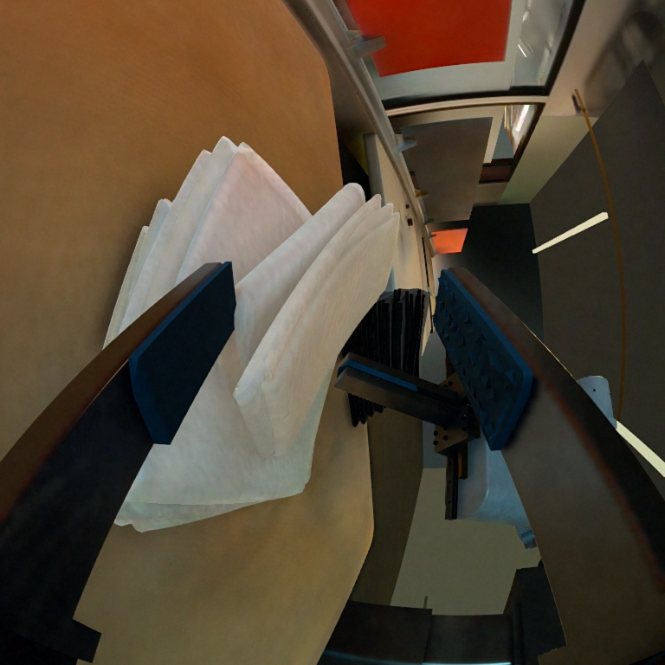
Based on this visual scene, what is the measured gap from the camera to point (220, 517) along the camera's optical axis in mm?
187

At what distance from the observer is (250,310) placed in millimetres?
102

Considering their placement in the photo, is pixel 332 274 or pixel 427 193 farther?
pixel 427 193

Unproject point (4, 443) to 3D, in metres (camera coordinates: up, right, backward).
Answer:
(-0.042, -0.122, -0.074)

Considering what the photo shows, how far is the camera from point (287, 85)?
1.071 feet

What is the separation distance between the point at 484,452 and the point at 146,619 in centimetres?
23.3

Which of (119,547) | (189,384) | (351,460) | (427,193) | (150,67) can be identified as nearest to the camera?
(189,384)

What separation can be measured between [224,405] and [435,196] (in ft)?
5.910

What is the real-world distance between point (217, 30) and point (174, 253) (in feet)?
0.852

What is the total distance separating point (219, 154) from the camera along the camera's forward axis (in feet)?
0.388

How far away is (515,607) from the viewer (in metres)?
0.368

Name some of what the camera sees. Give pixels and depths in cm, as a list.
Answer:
- folded black towel [390, 357]: 41.1 cm
- folded white towel [275, 376]: 10.1 cm

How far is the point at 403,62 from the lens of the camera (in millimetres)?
553

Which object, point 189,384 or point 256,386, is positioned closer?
point 189,384

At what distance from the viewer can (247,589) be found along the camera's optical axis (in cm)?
19.6

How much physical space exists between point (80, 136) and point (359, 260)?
157 mm

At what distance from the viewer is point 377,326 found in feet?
1.337

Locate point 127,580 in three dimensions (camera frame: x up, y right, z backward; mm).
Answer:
(-125, -103, -110)
